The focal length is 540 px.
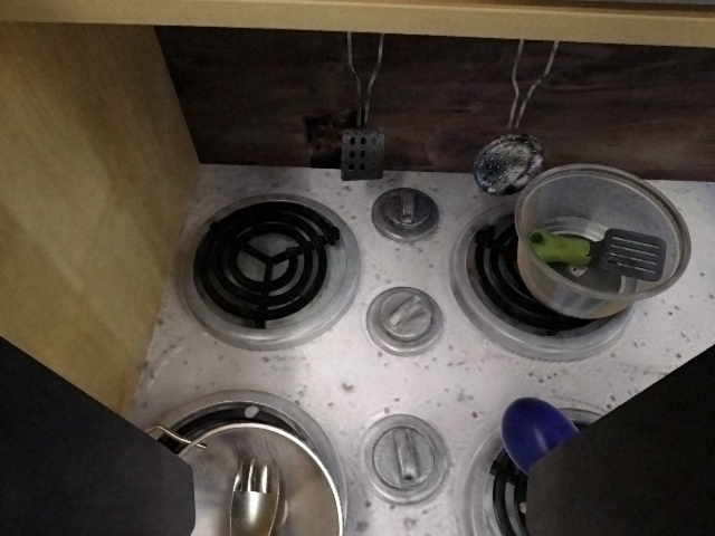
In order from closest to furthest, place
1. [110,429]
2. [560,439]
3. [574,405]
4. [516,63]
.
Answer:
[110,429], [560,439], [516,63], [574,405]

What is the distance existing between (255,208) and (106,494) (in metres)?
0.365

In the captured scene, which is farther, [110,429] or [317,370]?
[317,370]

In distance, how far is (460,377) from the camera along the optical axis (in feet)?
1.192

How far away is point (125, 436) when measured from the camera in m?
0.070

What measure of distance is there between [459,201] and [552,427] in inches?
8.42

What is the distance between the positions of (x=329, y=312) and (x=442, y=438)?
112 mm

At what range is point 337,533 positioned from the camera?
26.2cm

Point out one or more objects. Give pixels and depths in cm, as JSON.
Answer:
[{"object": "hanging slotted spatula", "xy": [370, 160], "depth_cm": 37.1}, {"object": "stove knob", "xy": [412, 314], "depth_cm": 37.3}, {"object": "hanging silver skimmer", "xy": [535, 166], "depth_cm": 37.2}, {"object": "fork", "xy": [254, 508], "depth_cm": 28.5}]

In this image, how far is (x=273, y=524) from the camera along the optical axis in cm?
28.0

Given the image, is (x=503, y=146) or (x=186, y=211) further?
(x=186, y=211)

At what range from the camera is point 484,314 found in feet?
1.236

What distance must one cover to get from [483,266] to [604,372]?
10.8 centimetres

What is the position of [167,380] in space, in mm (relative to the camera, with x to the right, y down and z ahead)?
(-127, 75, 362)

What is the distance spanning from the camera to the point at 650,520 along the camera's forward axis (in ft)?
0.194

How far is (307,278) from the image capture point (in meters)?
0.385

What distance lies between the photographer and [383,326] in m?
0.372

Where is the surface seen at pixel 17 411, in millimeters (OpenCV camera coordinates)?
(-31, 13, 50)
